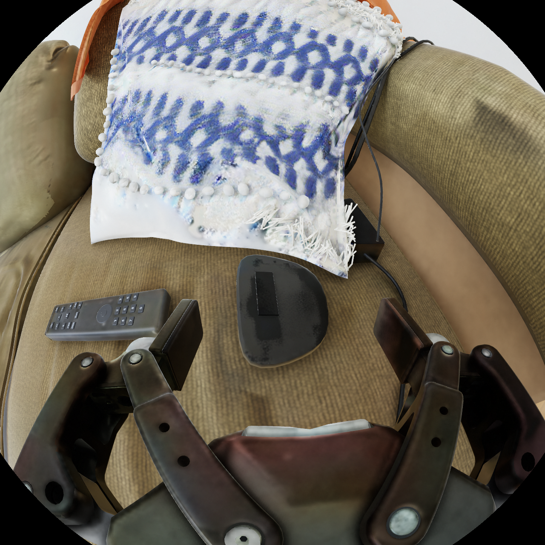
Query: Determine if point (114, 90) is positioned left of the end effector.
Result: yes
Query: Determine if the black remote control at (105, 314) is positioned left of the end effector.
Result: yes
Query: Determine if the black cable at (368, 125) is positioned left of the end effector.
Result: no
Query: Determine if point (266, 114) is positioned left of the end effector.
Result: yes
Query: Determine if point (167, 108) is positioned left of the end effector.
Result: yes
Query: how much up/down does the arm need to go, in the gripper frame, to face the black remote control at (105, 314) straight on
Roughly is fine.
Result: down: 4 centimetres
